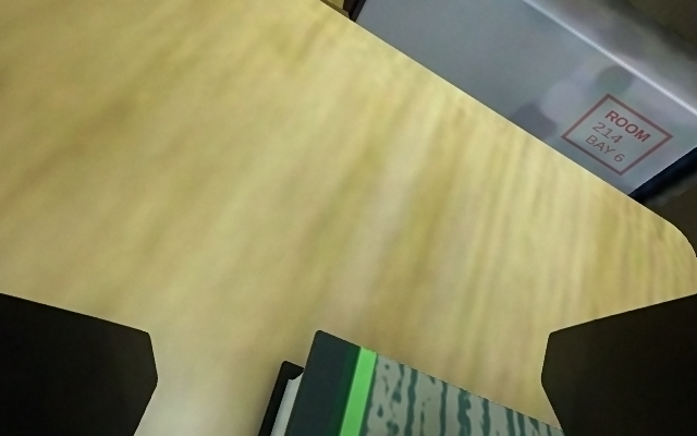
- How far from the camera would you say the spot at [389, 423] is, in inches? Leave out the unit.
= 4.9
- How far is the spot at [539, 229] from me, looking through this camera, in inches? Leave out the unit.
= 8.9
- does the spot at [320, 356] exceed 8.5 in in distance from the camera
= nope
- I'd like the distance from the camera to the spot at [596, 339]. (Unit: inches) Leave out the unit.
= 3.2
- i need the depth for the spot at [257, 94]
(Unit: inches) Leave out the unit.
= 8.0
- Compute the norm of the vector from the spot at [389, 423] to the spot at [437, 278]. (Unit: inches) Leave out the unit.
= 3.0
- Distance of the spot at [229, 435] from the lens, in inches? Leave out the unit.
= 5.5
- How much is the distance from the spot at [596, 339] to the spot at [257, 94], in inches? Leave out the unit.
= 6.1
